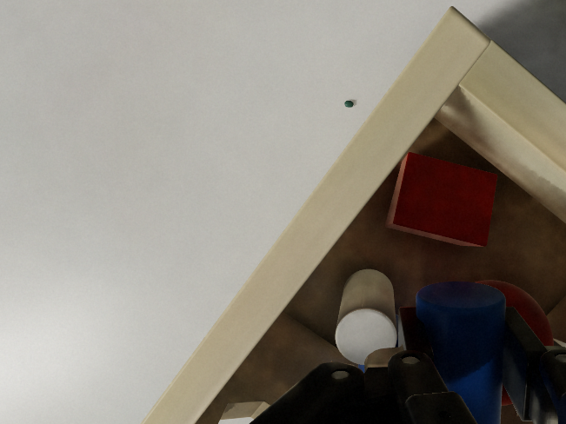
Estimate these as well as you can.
Quick one: depth of the red block at (456, 215)? (Unit: cm)
18.3 centimeters.
Which is farther from the spot the photo was taken from, the point at (209, 36) or the point at (436, 398)?
The point at (209, 36).
Quick one: depth of the point at (331, 135)? (Unit: cm)
22.8 centimeters.
